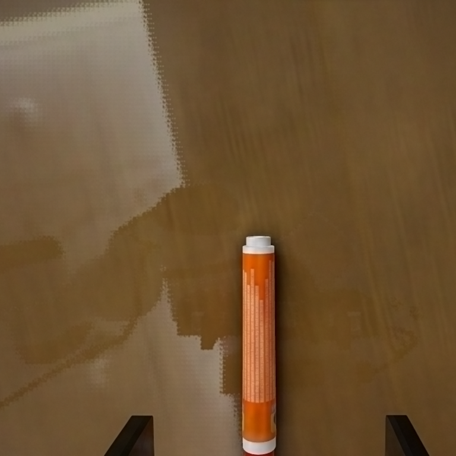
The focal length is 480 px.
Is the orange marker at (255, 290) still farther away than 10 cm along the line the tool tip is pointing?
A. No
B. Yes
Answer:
A. No
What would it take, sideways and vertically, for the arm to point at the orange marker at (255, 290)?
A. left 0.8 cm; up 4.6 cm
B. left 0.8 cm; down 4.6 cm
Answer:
A. left 0.8 cm; up 4.6 cm
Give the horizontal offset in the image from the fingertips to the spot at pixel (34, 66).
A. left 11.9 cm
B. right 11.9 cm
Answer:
A. left 11.9 cm
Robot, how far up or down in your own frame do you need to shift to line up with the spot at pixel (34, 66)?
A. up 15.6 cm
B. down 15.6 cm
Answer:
A. up 15.6 cm
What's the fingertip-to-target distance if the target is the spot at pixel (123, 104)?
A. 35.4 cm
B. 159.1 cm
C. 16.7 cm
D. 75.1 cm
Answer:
C. 16.7 cm
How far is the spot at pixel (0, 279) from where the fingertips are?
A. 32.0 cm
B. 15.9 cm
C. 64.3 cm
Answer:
B. 15.9 cm
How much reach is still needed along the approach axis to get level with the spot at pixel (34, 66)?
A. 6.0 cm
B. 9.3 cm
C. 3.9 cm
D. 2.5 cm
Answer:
A. 6.0 cm
